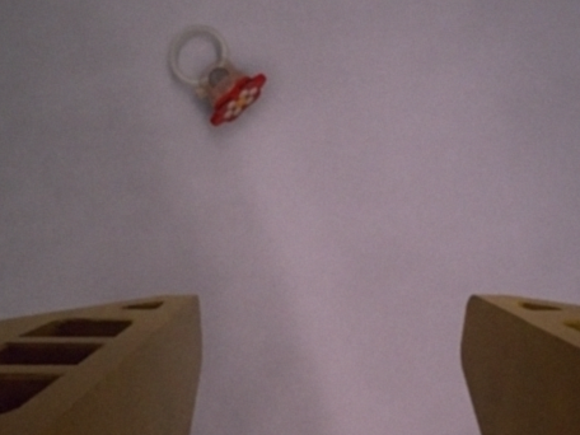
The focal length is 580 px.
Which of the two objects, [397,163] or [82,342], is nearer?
[82,342]

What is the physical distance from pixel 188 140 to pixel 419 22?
0.093 metres

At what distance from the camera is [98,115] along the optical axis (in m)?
0.211

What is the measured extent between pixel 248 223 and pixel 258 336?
4.4cm

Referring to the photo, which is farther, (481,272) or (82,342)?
(481,272)

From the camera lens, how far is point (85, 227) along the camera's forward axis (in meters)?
0.215

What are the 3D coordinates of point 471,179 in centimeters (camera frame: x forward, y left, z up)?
(21.3, -6.7, 1.4)

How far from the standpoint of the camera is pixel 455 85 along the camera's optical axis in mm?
209

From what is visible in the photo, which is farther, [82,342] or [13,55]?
[13,55]

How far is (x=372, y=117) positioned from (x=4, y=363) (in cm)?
16.8

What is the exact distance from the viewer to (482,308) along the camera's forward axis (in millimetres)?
92

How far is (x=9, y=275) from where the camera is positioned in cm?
21.8

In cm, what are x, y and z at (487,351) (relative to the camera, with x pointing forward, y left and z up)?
(9.0, -3.1, -2.1)

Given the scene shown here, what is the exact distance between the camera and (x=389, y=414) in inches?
8.78

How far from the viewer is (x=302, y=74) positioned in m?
0.209

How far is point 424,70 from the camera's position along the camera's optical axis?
0.208 meters

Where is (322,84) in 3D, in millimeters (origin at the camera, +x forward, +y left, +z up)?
(209, -12, 48)

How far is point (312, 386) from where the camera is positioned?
0.728 feet

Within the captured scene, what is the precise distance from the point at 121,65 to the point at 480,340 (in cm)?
16.5

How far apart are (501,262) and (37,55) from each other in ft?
0.612

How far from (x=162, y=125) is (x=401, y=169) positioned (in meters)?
0.089
